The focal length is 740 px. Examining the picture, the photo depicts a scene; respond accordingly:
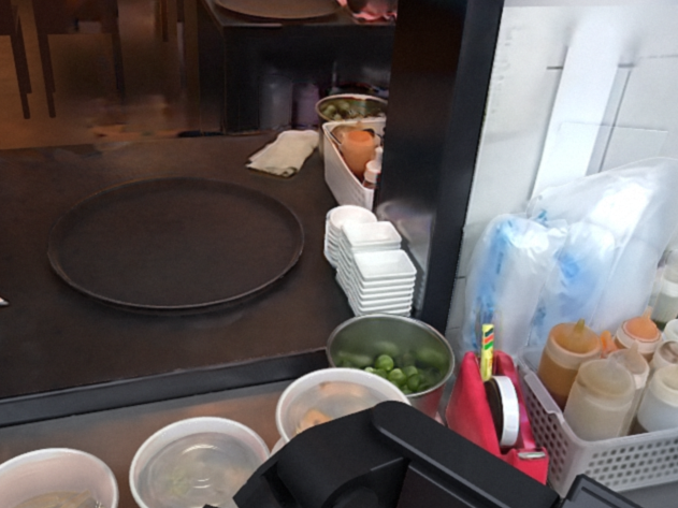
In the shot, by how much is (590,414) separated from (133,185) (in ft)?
2.861

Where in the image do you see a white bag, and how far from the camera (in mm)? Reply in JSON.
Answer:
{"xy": [630, 211], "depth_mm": 916}

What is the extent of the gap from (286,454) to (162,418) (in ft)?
1.437

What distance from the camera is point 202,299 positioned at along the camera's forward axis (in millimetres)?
1084

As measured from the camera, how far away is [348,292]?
1072mm

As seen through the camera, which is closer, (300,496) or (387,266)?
(300,496)

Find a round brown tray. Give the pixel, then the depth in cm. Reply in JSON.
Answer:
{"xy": [193, 229], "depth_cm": 124.5}

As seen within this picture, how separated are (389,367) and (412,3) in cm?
47.7

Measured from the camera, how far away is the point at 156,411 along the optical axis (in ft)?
3.139

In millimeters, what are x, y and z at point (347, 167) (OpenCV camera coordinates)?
(14, -146, 1245)

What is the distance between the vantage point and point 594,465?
83.9cm

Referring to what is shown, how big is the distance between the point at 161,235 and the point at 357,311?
0.382 meters

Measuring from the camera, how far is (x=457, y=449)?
21.69 inches

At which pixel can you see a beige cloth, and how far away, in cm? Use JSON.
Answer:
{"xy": [296, 143], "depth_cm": 151.9}

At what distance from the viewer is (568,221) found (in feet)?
3.119

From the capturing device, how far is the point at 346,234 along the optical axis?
1.089 m

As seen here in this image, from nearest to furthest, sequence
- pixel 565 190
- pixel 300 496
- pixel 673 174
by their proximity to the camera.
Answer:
pixel 300 496, pixel 673 174, pixel 565 190

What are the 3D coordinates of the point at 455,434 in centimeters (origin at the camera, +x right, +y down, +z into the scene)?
(8.8, 13.7, 56.5)

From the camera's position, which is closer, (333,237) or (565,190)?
(565,190)

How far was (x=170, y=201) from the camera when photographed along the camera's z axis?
1318 mm
